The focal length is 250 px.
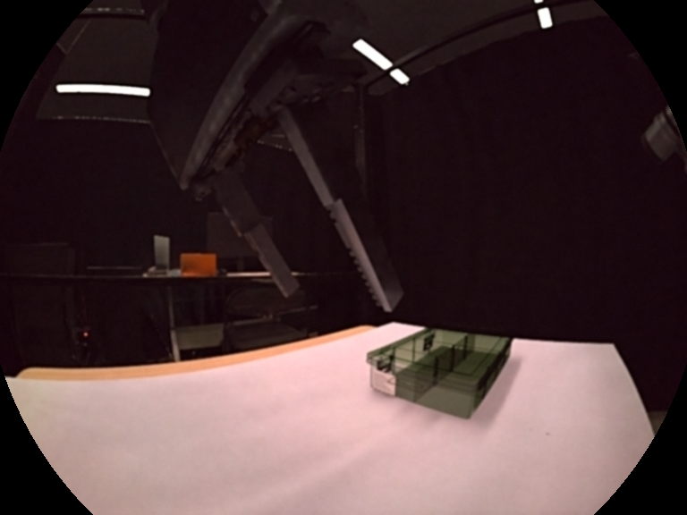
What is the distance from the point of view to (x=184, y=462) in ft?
0.371

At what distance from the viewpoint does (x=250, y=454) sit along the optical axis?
0.141 m

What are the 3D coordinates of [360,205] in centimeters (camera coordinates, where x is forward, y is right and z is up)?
(9.5, 0.6, 2.0)

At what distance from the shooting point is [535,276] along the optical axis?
88.9 centimetres

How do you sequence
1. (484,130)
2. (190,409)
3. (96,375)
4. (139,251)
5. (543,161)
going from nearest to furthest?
(190,409), (96,375), (543,161), (484,130), (139,251)

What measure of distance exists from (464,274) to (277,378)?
1.079 m

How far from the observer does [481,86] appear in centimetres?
102.3

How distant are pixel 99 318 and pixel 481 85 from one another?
2844 mm

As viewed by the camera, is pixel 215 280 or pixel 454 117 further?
pixel 454 117

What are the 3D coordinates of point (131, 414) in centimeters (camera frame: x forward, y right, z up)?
(14.7, -21.3, -15.8)

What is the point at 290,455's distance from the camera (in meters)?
0.147

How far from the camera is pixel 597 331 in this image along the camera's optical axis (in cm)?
61.9

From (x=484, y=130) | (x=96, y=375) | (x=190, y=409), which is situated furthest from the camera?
(x=484, y=130)

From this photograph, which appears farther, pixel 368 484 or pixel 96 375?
pixel 96 375

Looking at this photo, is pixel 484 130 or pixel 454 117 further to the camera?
pixel 454 117

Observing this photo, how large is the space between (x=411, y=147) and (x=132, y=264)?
2130 mm

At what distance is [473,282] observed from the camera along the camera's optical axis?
1.099 m

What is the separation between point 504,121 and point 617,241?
32.10 inches

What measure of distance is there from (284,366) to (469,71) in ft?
5.478

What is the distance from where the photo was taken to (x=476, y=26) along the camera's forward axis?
30.64 inches

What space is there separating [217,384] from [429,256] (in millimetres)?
1259

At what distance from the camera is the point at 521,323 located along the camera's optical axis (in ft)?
2.973

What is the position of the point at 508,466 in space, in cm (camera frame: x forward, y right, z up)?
(10.4, 11.9, -15.0)
